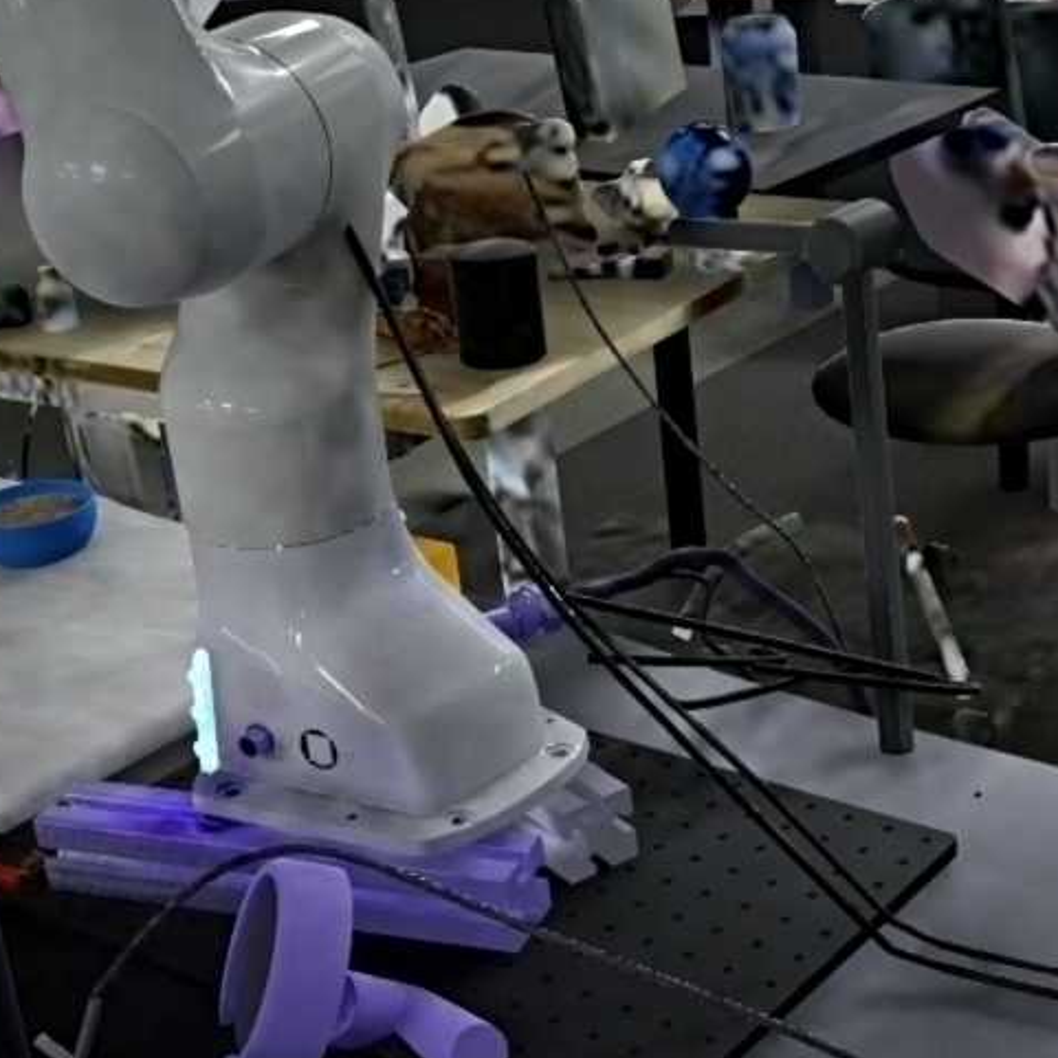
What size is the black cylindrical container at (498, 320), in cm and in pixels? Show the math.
Actual size ≈ 11.3 cm
Edge pixels: (489, 239), (506, 369)
Size in pixels = √((506 − 489)² + (369 − 239)²) = 131 px
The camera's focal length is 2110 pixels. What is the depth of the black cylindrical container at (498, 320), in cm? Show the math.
Depth = focal length × actual size ÷ size in pixels = 2110 × 11.3 ÷ 131 = 182.0 cm
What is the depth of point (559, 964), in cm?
107.6
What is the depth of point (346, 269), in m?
1.078
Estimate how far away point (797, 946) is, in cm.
107.5
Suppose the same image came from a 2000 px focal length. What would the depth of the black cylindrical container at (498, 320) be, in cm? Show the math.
Depth = focal length × actual size ÷ size in pixels = 2000 × 11.3 ÷ 131 = 172.5 cm
